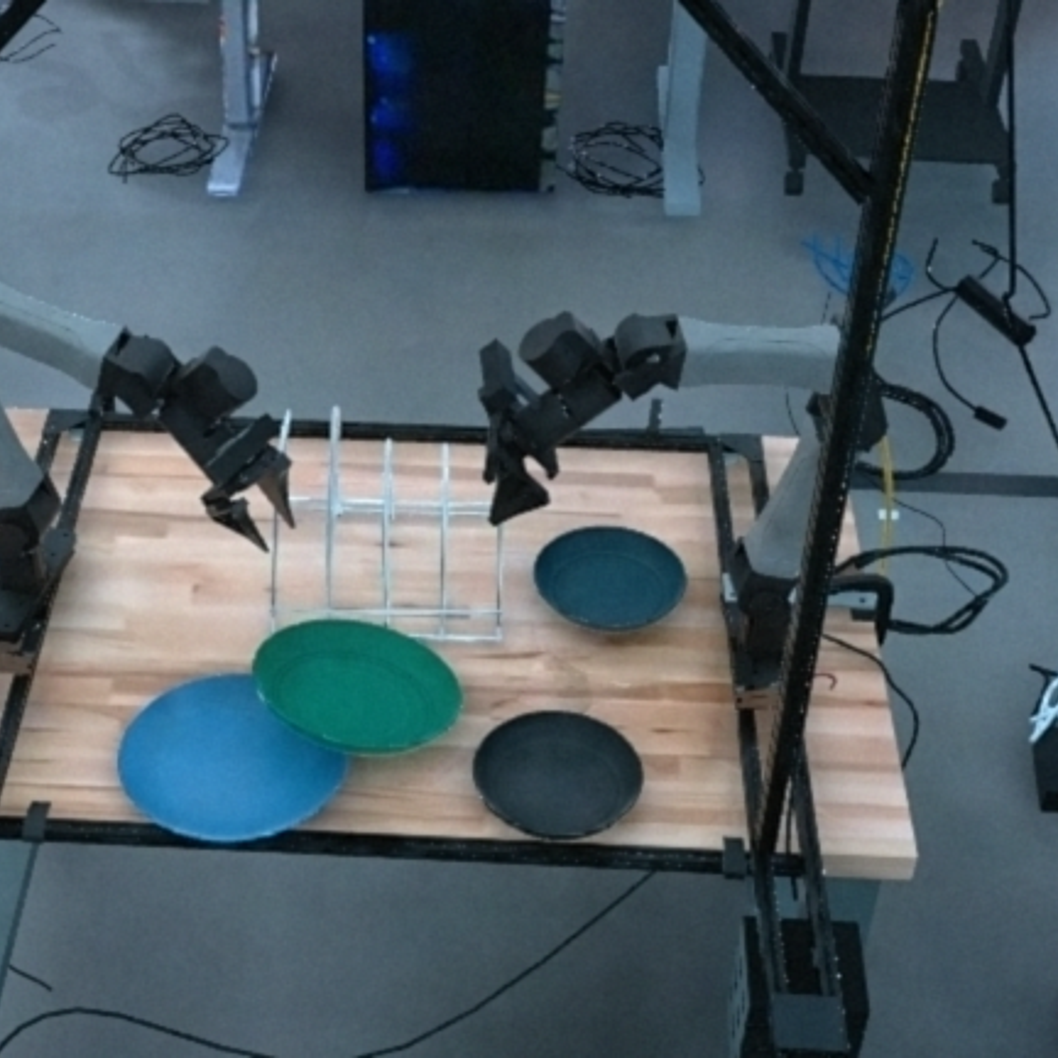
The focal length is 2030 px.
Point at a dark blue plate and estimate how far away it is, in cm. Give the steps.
Pixel: (613, 598)
Endpoints: (534, 580), (687, 580)
Apparent size = 687 − 534 = 153 px
Actual size ≈ 19.3 cm
Depth = focal length × actual size / apparent size = 2030 × 19.3 / 153 = 256.1 cm
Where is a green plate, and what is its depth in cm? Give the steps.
Pixel: (378, 677)
Endpoints: (257, 688), (460, 688)
Apparent size = 460 − 257 = 203 px
Actual size ≈ 24.3 cm
Depth = focal length × actual size / apparent size = 2030 × 24.3 / 203 = 243.0 cm
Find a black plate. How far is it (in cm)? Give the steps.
Pixel: (564, 765)
Endpoints: (472, 775), (643, 775)
Apparent size = 643 − 472 = 171 px
Actual size ≈ 19.4 cm
Depth = focal length × actual size / apparent size = 2030 × 19.4 / 171 = 230.3 cm
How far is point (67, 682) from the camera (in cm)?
244.8
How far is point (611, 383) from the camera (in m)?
2.19
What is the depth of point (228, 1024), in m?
3.03
